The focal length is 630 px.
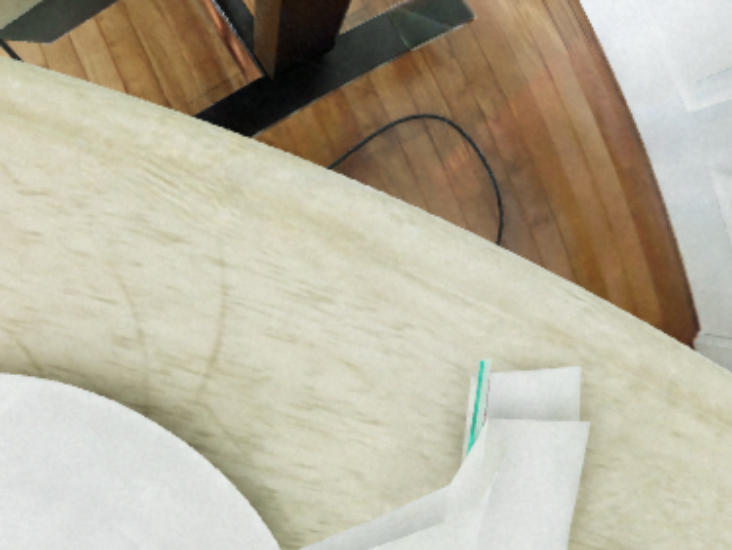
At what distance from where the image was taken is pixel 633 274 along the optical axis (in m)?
1.192

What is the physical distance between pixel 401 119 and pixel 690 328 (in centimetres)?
74.0

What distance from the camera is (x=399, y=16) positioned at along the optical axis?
97.3 cm

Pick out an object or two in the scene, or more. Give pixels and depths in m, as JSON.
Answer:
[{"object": "white plate", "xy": [8, 521], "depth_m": 0.151}]

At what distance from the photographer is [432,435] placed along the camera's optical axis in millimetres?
175

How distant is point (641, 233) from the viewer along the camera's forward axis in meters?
1.196

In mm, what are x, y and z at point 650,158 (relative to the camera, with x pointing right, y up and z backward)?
(584, 244, -1184)

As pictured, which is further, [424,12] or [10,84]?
[424,12]

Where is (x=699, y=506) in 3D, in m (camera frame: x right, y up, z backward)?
(0.123, -0.077, -0.193)

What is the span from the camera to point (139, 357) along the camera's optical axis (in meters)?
0.162

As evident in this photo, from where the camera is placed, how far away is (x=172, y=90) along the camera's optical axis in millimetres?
1035

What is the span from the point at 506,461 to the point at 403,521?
84 mm

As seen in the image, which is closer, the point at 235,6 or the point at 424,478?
the point at 424,478

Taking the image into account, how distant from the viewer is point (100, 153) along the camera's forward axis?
6.27 inches

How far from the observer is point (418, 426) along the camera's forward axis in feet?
0.573

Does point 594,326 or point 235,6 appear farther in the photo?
point 235,6

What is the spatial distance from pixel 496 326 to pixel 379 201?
0.049 m

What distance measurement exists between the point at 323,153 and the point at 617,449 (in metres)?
0.947
